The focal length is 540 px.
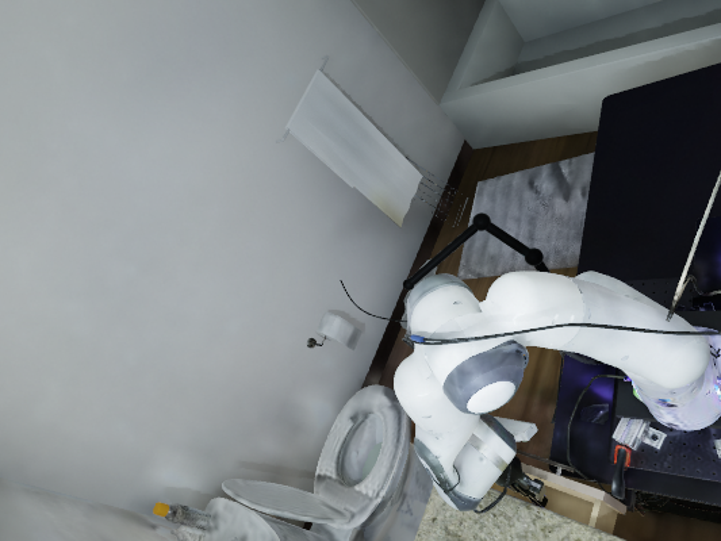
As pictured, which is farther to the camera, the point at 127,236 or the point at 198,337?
the point at 198,337

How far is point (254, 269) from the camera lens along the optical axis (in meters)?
2.265

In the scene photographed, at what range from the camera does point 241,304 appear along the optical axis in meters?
2.230

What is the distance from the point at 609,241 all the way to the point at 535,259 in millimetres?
321

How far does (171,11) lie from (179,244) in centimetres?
85.4

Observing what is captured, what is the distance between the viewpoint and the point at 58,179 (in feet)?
5.766

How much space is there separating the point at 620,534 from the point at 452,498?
1.108 meters

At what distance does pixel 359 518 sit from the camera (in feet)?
6.322

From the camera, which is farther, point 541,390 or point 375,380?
point 375,380

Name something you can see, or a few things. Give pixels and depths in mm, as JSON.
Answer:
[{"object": "toilet lid", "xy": [267, 499], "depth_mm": 1763}]

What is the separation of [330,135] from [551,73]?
3.442ft

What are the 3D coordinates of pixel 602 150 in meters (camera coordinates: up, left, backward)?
(0.360, -0.727, -1.640)

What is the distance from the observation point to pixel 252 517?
1742mm

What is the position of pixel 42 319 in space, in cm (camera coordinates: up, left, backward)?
(-16.0, 103.4, -174.5)

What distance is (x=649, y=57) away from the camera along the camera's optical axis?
2177mm

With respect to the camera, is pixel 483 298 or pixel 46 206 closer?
pixel 46 206

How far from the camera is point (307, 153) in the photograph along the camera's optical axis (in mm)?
2418

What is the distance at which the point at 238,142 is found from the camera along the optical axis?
2.187 meters
